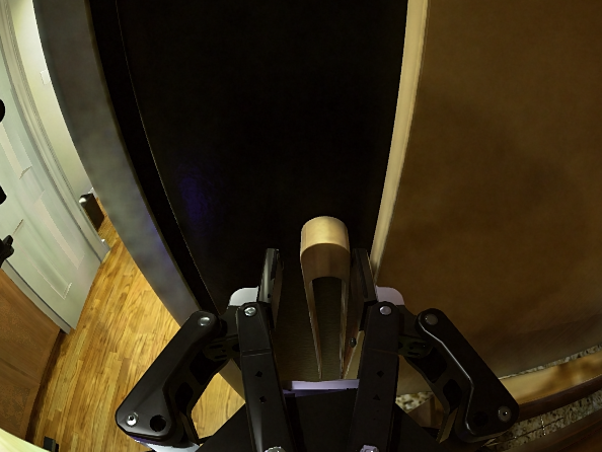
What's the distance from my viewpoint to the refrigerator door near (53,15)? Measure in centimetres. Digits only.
7.3
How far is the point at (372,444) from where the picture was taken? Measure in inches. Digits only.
2.5
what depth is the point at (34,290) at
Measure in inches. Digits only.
44.0
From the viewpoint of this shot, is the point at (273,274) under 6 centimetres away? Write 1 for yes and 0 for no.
0
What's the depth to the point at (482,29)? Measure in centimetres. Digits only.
6.5
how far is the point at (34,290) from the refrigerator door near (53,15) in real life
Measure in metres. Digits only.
1.770
